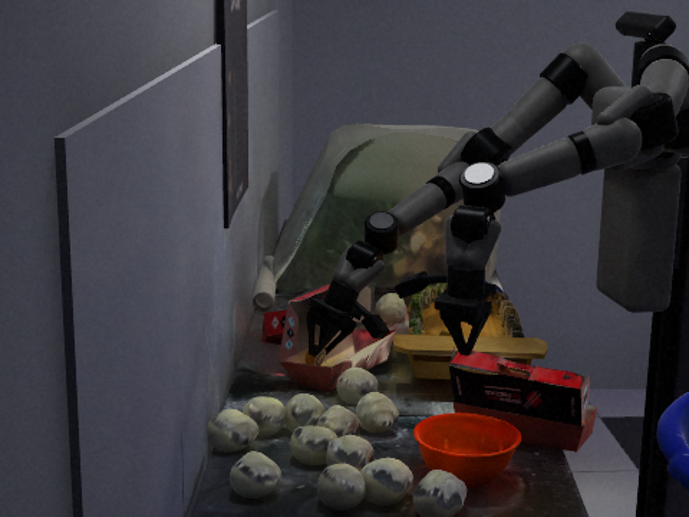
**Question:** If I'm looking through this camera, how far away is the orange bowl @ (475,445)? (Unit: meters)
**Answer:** 1.81m

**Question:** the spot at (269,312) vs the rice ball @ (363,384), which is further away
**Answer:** the spot at (269,312)

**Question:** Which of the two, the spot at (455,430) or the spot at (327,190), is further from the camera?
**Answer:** the spot at (327,190)

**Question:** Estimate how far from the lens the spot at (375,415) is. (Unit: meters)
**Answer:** 1.90m

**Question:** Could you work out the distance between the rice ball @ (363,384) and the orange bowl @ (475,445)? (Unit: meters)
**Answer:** 0.28m

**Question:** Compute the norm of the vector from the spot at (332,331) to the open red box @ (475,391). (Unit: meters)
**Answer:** 0.34m

